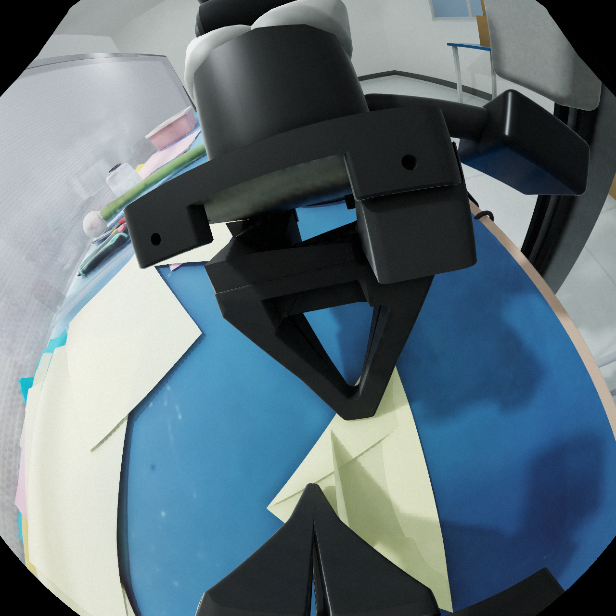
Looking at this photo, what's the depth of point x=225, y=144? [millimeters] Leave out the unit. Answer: 58
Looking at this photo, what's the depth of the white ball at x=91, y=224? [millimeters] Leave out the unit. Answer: 398
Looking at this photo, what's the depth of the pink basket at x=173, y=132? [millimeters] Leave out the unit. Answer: 770
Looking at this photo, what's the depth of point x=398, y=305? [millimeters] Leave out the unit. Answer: 74
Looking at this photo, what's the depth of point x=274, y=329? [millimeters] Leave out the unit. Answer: 82
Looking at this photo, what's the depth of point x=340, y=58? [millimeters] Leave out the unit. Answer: 52
